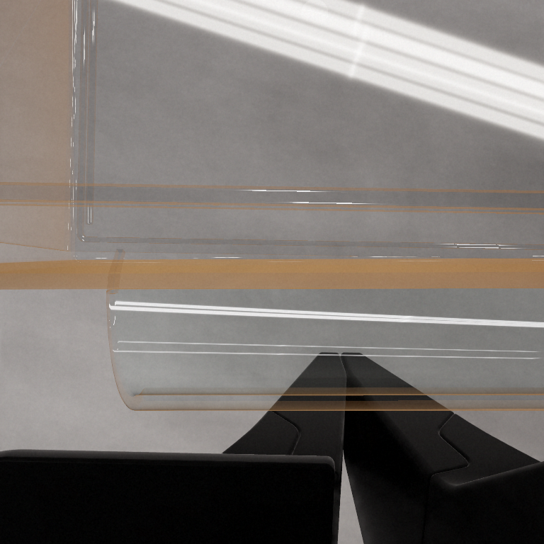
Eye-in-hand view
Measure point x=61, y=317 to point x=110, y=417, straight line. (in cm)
3.5

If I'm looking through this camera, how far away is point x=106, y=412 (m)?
0.163

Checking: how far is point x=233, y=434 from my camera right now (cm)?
16.3

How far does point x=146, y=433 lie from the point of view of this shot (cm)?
16.3

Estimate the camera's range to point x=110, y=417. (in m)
0.163

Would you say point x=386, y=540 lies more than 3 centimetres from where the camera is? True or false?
true

